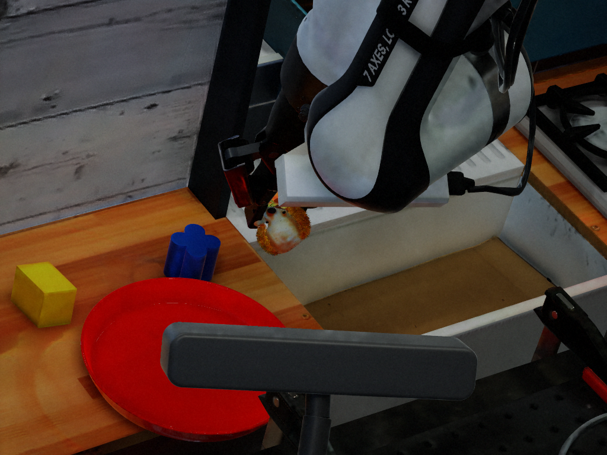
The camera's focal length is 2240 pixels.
Query: what depth is pixel (223, 66) at
A) 6.3 ft
B) 3.8 ft
C) 2.3 ft
Result: A) 6.3 ft
Query: how far away is the blue block at (192, 253) from the camera in this shot
A) 13.4 ft
B) 9.1 ft
C) 19.8 ft
D) 6.2 ft
Result: D) 6.2 ft
Query: Estimate the distance between the camera and pixel (102, 388).
A) 1.3 ft
B) 5.8 ft
C) 2.7 ft
D) 12.4 ft
Result: B) 5.8 ft
Query: How far is pixel (359, 256) from where the picture was taken?
A) 6.8 ft
B) 2.2 ft
C) 1.2 ft
D) 3.8 ft
Result: A) 6.8 ft
Query: If I'm looking through this camera, how far away is the yellow block at (47, 288)?
A) 18.6 ft
B) 8.7 ft
C) 12.7 ft
D) 5.9 ft
Result: D) 5.9 ft
